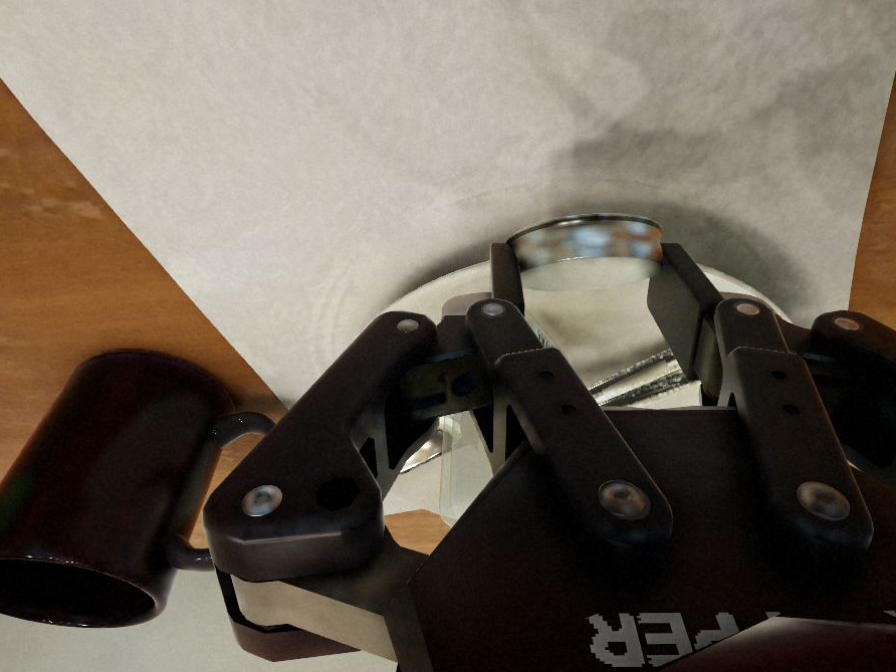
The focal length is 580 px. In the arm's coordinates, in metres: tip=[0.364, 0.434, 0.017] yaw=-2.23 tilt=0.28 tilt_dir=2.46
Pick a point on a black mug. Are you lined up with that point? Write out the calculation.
Black mug: pixel (80, 510)
Spot straight below the gripper: (560, 168)
Offset right in the image ≈ -0.185 m
Offset up in the image ≈ -0.108 m
Image right, in the arm's axes = (cos(yaw), sin(yaw)) = (cos(-2.23), sin(-2.23)) = (-0.612, -0.790)
Image up, in the arm's axes = (-sin(yaw), cos(yaw)) = (0.790, -0.612)
Move = offset right × image right + offset up × image up = -0.185 × (-0.612, -0.790) + (-0.108) × (0.790, -0.612) = (0.028, 0.212) m
Goal = tip + move = (0.364, 0.434) + (0.028, 0.212) = (0.392, 0.646) m
Distance to move = √(0.028² + 0.212²) = 0.214 m
Lined up (within 0.02 m)? 0.214 ≥ 0.02, so no
